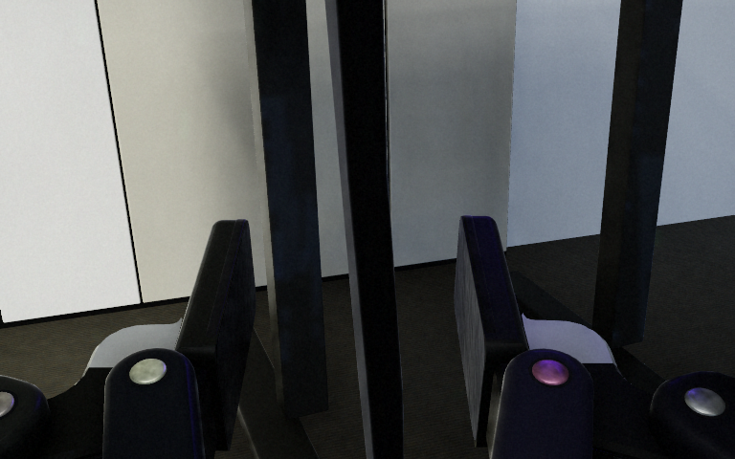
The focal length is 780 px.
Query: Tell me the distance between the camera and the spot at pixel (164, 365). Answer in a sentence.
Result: It's roughly 0.10 meters from the lens.
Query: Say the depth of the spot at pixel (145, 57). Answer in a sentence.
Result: It's 1.48 meters away.
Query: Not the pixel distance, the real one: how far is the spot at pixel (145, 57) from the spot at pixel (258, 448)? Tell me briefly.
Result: Roughly 0.78 meters in a straight line.
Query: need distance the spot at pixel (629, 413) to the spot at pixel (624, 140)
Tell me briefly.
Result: Looks like 1.20 meters.
